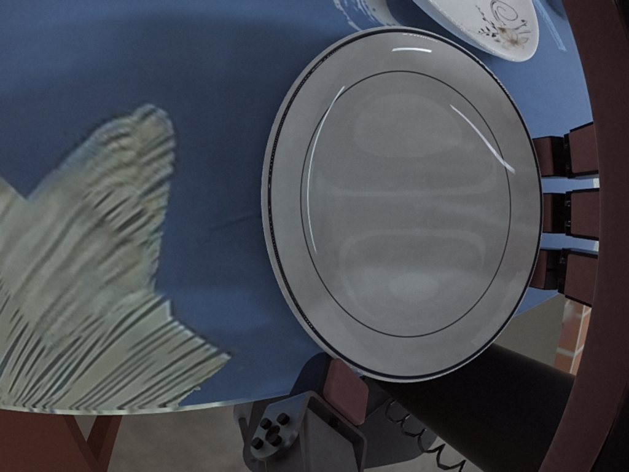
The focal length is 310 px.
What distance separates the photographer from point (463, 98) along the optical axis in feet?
0.487

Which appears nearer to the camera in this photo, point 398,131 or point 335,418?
point 335,418

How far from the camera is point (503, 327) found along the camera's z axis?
148 mm

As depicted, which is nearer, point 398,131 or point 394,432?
point 398,131

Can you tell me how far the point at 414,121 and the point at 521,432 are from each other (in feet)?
1.084

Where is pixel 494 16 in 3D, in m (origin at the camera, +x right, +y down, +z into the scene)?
(0.146, -0.177, 0.173)

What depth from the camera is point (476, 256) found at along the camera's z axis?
0.541 feet

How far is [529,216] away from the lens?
0.526 feet

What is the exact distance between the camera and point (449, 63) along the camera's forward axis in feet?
0.443

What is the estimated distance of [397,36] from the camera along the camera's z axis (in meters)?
0.118

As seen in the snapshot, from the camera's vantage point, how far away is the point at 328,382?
99mm

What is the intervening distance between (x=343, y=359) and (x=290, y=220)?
0.058m

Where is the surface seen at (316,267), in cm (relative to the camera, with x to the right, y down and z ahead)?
(0.1, 1.3, 12.5)

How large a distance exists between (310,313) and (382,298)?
0.152 ft

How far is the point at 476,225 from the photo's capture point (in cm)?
16.5

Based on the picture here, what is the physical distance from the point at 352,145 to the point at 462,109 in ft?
0.253

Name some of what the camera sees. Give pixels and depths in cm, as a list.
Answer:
- white plate (363,137): 13.6 cm

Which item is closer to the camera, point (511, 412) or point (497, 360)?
point (511, 412)
